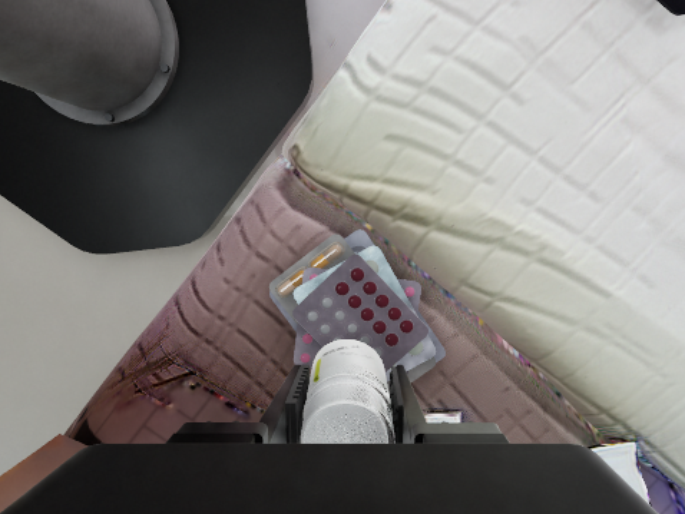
the spot at pixel (224,504) depth: 8.2 cm.
viewer distance to the pill blister pack located at (327,309): 22.9 cm.
distance from camera to the white pill bottle located at (351,355): 18.4 cm.
deeper object, the spot at pixel (65,161) vs the spot at pixel (459,428): The spot at pixel (65,161).
